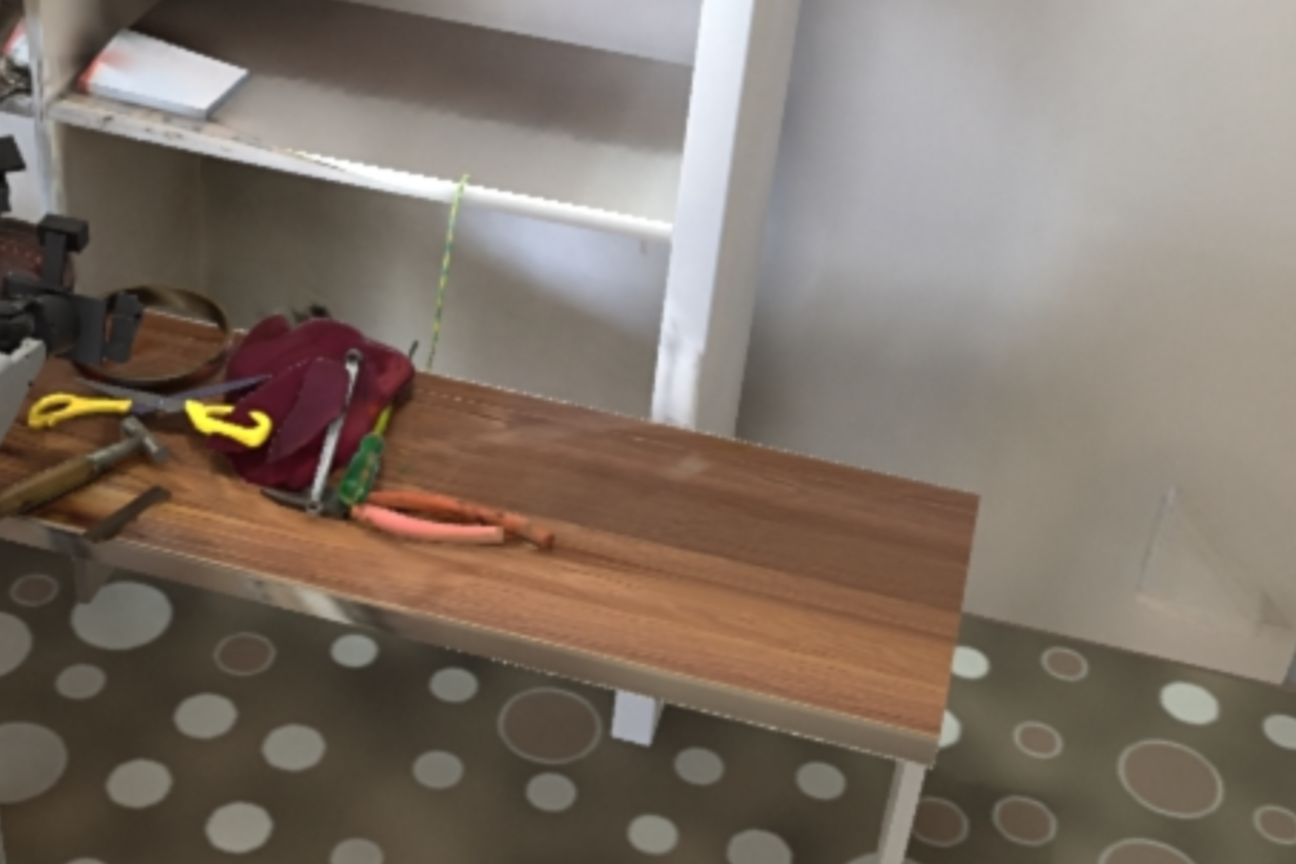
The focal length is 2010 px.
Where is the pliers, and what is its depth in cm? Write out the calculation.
Pixel: (344, 510)
Edge pixels: (323, 496), (551, 541)
Span in pixels = √((551 - 323)² + (541 - 496)²) = 232 px
Actual span ≈ 23.5 cm
Distance from the camera = focal length × actual span / span in pixels = 2010 × 23.5 / 232 = 203.6 cm
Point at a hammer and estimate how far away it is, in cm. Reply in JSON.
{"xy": [64, 473], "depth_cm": 197.8}
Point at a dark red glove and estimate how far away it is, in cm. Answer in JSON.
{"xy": [290, 393], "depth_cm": 207.0}
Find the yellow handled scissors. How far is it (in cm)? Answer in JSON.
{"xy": [201, 421], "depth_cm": 203.2}
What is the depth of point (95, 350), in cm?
192.7
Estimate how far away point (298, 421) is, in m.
2.030
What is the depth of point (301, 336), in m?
2.167
